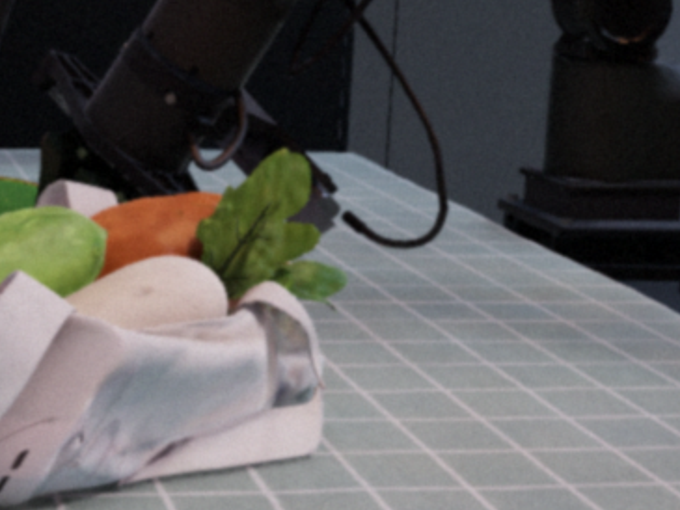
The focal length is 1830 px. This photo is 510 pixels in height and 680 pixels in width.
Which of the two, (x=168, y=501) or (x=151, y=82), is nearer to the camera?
(x=168, y=501)

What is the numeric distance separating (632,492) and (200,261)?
193 mm

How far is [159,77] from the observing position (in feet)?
2.843

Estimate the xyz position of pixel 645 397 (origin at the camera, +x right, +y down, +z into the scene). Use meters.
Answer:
(0.139, 0.065, 0.844)

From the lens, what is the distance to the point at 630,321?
101.1 centimetres

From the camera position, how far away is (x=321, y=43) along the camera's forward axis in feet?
8.961

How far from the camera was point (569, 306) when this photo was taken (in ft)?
3.420

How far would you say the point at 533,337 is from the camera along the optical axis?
955 mm

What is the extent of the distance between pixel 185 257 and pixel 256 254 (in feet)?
0.110

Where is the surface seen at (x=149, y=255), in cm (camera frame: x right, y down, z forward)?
(-7.7, 0.0, 73.6)

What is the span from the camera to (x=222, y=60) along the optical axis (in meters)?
0.868

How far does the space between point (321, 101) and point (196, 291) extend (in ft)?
6.779

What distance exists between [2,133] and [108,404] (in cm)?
206.3

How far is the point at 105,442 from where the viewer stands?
63.6cm

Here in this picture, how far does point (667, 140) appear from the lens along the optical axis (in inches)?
50.17

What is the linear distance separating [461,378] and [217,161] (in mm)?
157

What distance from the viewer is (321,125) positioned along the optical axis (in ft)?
9.037

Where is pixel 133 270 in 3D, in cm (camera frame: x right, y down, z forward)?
(-7.9, 0.6, 69.6)

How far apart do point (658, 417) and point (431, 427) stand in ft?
0.353
